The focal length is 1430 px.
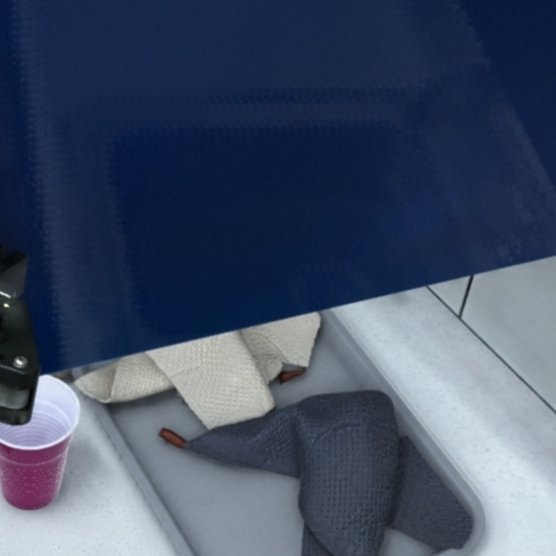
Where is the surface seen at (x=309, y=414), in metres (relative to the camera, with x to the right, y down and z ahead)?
(0.032, 0.137, 1.437)

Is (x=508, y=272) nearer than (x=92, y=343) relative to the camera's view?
No

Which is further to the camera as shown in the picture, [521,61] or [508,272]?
[508,272]

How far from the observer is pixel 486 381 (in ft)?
5.201

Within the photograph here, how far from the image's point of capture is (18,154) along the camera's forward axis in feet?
2.120

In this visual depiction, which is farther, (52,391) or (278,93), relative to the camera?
(52,391)

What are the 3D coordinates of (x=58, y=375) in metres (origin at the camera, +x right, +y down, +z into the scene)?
(-0.229, 0.101, 1.486)

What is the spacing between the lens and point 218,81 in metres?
0.666

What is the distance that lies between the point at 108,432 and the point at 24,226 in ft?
2.582

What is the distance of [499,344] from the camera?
160.1cm

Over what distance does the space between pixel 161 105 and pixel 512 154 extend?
0.741 feet

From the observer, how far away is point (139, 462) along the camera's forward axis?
56.34 inches

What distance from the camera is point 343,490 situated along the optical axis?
4.557ft

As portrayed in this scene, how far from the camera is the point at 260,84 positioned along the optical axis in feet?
2.224

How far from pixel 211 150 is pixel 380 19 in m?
0.102

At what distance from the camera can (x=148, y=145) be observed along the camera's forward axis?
0.676 m

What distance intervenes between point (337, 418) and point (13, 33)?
0.877 meters
